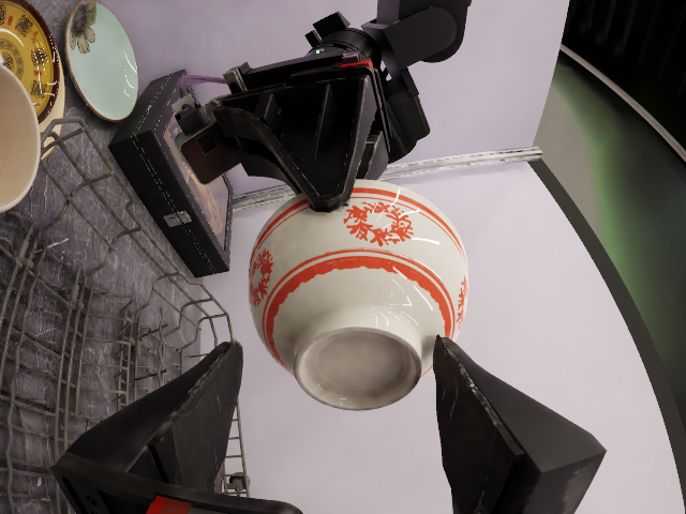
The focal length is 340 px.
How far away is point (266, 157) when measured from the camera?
196mm

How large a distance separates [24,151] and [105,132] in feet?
1.033

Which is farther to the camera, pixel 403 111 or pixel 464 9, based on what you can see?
pixel 403 111

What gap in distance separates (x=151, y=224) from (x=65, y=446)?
0.385 meters

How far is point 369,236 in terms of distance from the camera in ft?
0.410

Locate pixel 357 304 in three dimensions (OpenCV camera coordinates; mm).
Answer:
(5, 17, 121)

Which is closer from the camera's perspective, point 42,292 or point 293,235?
point 293,235

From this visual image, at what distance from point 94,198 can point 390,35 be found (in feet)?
1.290

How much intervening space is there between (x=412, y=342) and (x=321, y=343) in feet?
0.110

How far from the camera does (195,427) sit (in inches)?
3.34

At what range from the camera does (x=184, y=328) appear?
0.562 m

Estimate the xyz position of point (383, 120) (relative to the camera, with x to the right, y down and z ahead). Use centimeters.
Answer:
(2.3, -7.7, 18.2)

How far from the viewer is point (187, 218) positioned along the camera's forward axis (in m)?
0.529

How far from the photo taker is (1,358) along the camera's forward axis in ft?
0.550

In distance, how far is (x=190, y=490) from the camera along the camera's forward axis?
51 millimetres

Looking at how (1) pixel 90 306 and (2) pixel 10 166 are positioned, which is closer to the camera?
(2) pixel 10 166

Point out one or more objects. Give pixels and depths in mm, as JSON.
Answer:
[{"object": "metal wire dish rack", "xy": [70, 303], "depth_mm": 270}, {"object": "light green plate", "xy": [86, 34], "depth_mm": 309}]

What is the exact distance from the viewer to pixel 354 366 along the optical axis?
13.1 centimetres
